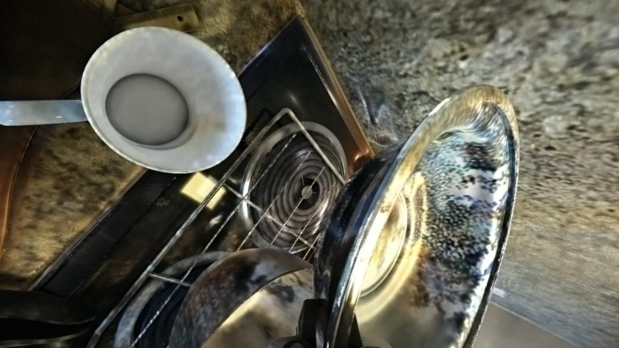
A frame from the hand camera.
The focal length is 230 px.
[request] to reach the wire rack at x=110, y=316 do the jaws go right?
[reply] nope
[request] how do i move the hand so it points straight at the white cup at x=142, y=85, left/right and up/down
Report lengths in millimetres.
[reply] In its own frame, the gripper should go toward the white cup at x=142, y=85 by 162mm left and 165mm up.
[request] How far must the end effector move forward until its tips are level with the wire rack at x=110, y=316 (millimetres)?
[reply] Along the gripper's pointing direction, the wire rack at x=110, y=316 lies ahead of the fingertips by 115mm.
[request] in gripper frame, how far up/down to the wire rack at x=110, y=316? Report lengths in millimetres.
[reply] In the end effector's frame, the vertical correction needed to align with the wire rack at x=110, y=316 is 59mm down.
